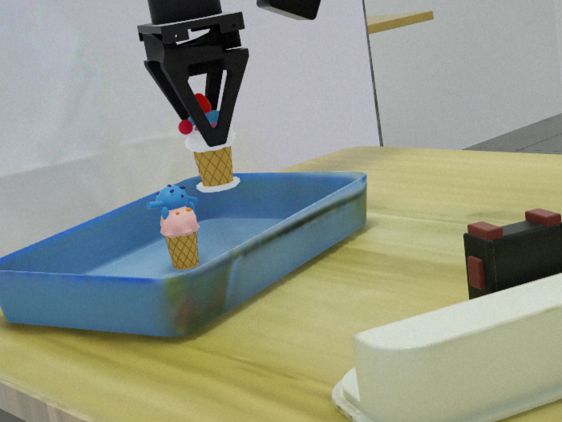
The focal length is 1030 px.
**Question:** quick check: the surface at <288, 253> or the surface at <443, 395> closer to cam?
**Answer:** the surface at <443, 395>

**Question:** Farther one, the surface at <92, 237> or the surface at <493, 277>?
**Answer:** the surface at <92, 237>

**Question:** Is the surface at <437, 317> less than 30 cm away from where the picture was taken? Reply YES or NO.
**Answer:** NO

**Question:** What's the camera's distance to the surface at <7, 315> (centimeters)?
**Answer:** 73.8 cm

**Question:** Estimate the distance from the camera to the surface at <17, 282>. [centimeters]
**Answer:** 71.5 cm

